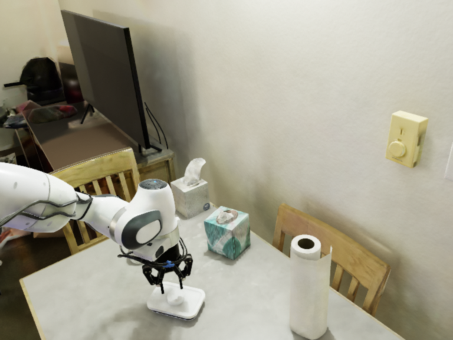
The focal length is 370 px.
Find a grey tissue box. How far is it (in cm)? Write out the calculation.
Location: (184, 188)
Endpoints: (187, 166), (193, 217)
Span in the image = √((193 − 187)² + (217 − 166)²) = 51 px
Real span ≈ 20.6 cm
Depth = focal length × real span ÷ span in the image = 370 × 20.6 ÷ 51 = 149.5 cm
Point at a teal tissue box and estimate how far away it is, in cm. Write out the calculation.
Location: (229, 228)
Endpoints: (226, 207), (228, 257)
Span in the image = √((228 − 226)² + (257 − 207)²) = 50 px
Real span ≈ 17.5 cm
Depth = focal length × real span ÷ span in the image = 370 × 17.5 ÷ 50 = 129.5 cm
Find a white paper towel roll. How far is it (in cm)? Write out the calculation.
Location: (304, 258)
Endpoints: (290, 287), (329, 287)
Span in the image = 329 − 290 = 39 px
Real span ≈ 9.5 cm
Depth = focal length × real span ÷ span in the image = 370 × 9.5 ÷ 39 = 90.1 cm
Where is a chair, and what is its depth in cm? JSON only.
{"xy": [87, 166], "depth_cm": 172.7}
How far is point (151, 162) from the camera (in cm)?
210.3
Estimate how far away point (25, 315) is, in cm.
210.0
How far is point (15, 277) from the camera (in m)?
2.377
